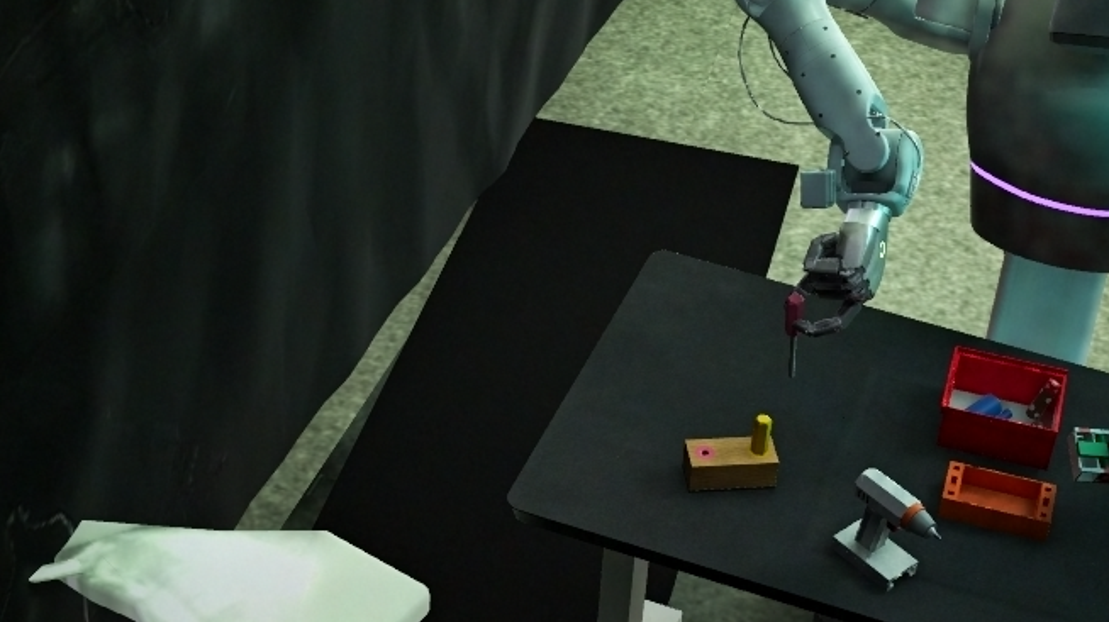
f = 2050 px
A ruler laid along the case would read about 0.14 m.
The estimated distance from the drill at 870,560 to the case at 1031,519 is 0.23 m.
